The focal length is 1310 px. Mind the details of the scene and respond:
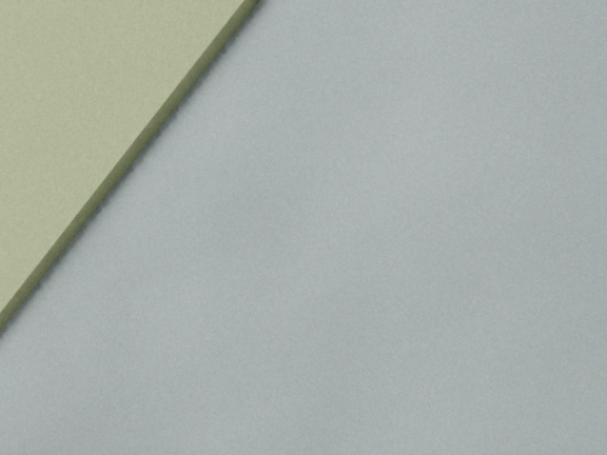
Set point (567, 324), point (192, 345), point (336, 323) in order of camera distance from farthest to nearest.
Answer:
1. point (192, 345)
2. point (336, 323)
3. point (567, 324)

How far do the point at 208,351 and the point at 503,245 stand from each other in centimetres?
14.4

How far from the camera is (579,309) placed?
0.401 meters

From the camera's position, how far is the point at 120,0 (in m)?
0.640

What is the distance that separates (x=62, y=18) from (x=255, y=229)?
0.216m

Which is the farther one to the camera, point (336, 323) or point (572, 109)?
point (336, 323)

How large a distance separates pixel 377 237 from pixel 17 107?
0.281m

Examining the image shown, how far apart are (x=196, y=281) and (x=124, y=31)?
153 mm

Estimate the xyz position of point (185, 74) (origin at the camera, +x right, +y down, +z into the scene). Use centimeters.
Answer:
(-5.2, -6.8, 58.0)

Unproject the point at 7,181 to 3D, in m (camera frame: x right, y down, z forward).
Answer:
(-0.150, -0.023, 0.664)

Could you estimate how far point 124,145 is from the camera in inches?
23.49

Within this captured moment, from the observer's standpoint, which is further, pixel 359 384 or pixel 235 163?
pixel 235 163

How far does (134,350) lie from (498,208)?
0.191 m

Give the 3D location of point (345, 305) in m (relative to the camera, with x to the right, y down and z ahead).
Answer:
(0.015, 0.028, 0.473)

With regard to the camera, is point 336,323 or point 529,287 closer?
point 529,287

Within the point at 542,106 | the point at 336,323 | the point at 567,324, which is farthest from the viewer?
the point at 336,323

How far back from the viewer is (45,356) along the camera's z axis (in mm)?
602

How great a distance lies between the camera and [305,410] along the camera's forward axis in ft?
1.546

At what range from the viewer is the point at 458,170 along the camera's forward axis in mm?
455

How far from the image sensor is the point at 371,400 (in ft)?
1.476

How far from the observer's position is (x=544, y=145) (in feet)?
1.414

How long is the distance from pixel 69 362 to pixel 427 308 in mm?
208

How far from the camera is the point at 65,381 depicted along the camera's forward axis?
584 millimetres
